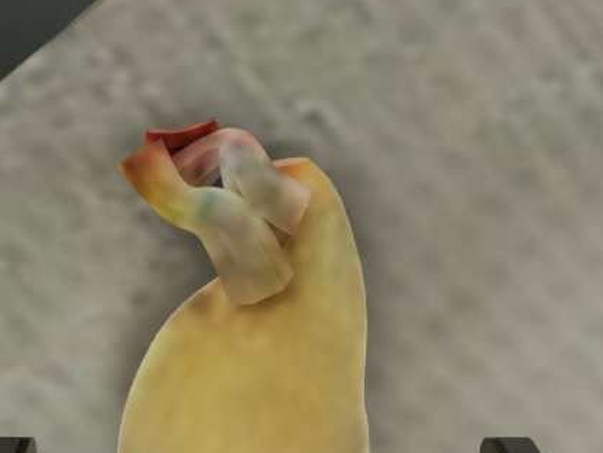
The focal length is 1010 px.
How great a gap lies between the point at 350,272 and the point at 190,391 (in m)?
0.033

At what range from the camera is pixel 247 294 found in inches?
6.25

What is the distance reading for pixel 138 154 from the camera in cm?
16.2

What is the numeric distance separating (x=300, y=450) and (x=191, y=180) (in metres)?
0.048

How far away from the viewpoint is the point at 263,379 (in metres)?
0.160

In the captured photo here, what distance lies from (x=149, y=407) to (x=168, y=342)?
11mm

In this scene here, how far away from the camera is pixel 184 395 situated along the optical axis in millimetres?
162

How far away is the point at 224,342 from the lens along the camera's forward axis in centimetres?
16.2

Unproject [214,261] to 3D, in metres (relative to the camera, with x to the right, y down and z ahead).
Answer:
(-0.014, 0.006, 0.160)

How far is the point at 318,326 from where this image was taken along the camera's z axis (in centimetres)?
16.4

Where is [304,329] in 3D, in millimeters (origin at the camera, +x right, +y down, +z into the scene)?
(0, 17, 163)

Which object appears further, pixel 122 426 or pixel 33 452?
pixel 122 426

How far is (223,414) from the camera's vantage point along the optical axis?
15.9 centimetres

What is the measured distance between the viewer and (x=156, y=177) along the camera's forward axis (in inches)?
6.40

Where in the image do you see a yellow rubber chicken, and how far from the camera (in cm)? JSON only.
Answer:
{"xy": [274, 349], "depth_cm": 16.1}

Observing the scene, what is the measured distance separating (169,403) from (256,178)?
0.039 metres
